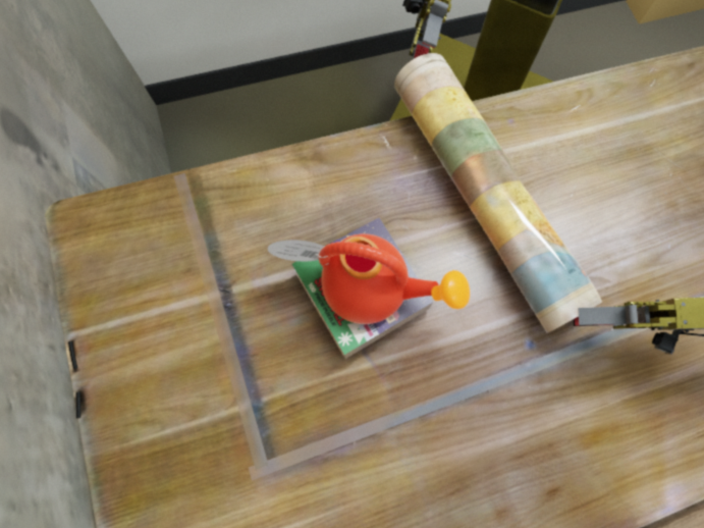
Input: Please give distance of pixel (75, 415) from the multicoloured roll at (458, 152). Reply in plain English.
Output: It comes to 66.4 cm.
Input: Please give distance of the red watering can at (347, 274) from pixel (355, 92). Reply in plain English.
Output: It comes to 142.8 cm.
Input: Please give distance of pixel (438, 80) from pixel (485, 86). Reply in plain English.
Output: It comes to 58.0 cm.
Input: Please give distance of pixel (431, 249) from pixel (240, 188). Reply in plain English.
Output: It comes to 32.5 cm.
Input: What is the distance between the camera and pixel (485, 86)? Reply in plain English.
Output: Depth: 132.5 cm.
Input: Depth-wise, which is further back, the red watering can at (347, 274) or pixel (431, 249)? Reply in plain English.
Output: That would be pixel (431, 249).
